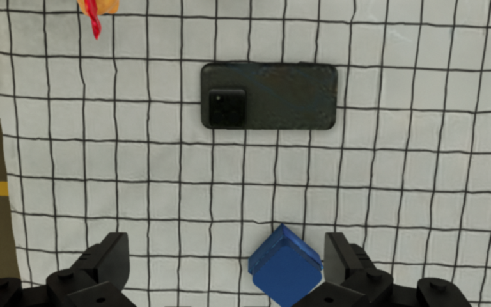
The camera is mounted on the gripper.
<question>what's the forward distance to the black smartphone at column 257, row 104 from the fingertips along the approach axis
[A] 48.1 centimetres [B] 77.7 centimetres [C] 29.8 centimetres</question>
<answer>C</answer>
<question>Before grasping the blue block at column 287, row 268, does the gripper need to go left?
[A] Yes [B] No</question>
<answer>B</answer>
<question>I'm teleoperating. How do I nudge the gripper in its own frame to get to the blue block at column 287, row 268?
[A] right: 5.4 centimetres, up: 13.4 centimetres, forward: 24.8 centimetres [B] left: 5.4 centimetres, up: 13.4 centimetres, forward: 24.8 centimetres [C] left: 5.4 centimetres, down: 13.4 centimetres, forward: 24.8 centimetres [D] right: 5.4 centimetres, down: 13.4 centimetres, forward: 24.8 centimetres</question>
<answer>D</answer>
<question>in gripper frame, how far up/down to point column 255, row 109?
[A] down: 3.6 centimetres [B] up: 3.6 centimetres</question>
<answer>B</answer>
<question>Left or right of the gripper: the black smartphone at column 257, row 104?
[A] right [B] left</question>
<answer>A</answer>
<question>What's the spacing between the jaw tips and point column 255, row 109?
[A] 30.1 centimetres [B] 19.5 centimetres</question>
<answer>A</answer>
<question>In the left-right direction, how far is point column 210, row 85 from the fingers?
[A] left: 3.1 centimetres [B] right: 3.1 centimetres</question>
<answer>A</answer>
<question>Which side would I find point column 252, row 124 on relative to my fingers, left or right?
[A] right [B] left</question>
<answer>A</answer>
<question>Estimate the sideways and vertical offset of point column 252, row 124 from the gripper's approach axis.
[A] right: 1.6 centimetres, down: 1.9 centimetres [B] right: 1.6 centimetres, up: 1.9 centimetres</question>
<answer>B</answer>
